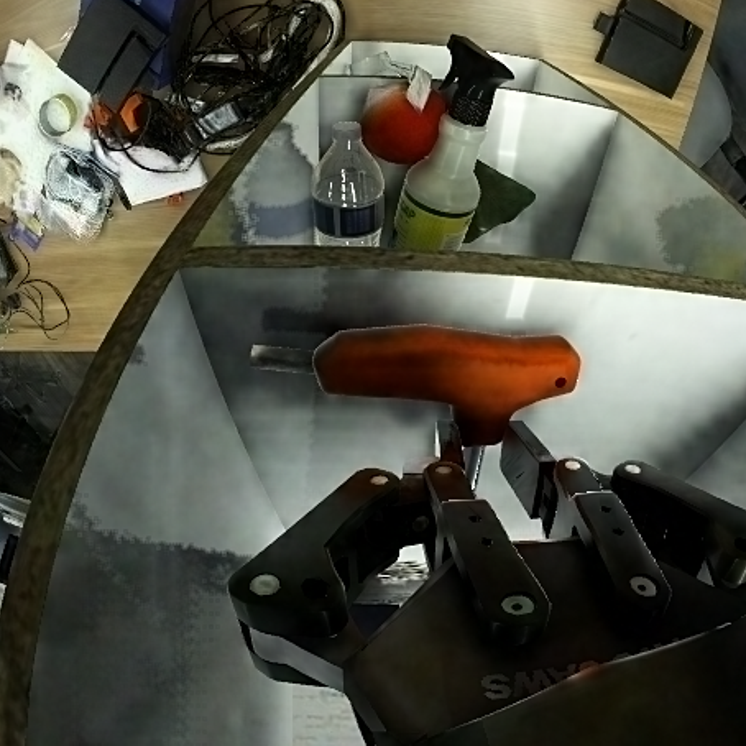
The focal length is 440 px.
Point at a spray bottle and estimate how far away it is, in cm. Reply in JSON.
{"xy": [428, 214], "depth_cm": 36.1}
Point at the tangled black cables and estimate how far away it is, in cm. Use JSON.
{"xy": [230, 79], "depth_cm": 55.9}
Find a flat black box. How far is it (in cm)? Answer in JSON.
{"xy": [663, 58], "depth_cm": 54.4}
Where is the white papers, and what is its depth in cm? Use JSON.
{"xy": [33, 69], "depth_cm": 45.6}
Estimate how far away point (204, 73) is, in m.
0.535
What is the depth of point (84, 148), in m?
0.597
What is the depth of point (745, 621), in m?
0.037
